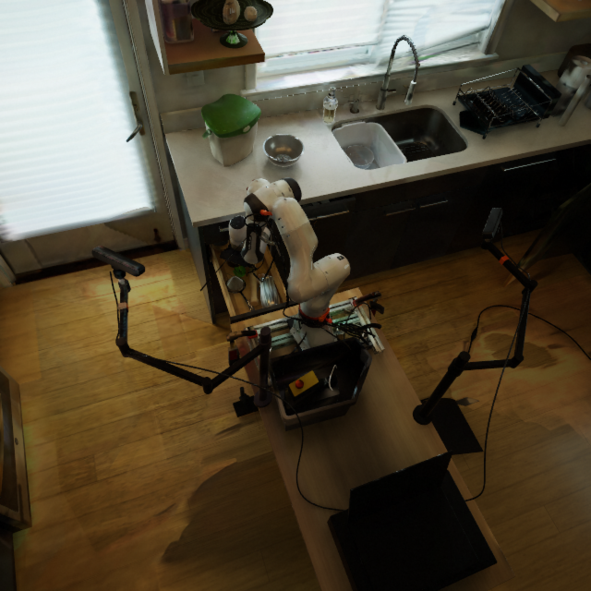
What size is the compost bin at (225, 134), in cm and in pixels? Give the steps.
Actual span ≈ 27.7 cm
Opposite edges: (217, 100), (249, 153)
Span in pixels = √((249 - 217)² + (153 - 100)²) = 62 px
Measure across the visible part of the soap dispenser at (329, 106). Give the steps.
Actual span ≈ 19.0 cm
Opposite edges: (325, 122), (335, 87)
Span in pixels = √((335 - 325)² + (122 - 87)²) = 36 px
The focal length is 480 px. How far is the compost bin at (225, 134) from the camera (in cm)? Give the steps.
Depth = focal length × actual span / span in pixels = 480 × 27.7 / 62 = 214.5 cm
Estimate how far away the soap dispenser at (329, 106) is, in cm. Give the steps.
Depth = focal length × actual span / span in pixels = 480 × 19.0 / 36 = 253.3 cm
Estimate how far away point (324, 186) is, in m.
2.303
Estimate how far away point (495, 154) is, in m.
2.514
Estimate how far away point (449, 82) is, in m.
2.803
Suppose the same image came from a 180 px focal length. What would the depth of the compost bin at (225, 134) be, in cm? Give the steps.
Depth = focal length × actual span / span in pixels = 180 × 27.7 / 62 = 80.4 cm
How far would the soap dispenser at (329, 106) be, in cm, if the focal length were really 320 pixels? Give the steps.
Depth = focal length × actual span / span in pixels = 320 × 19.0 / 36 = 168.9 cm
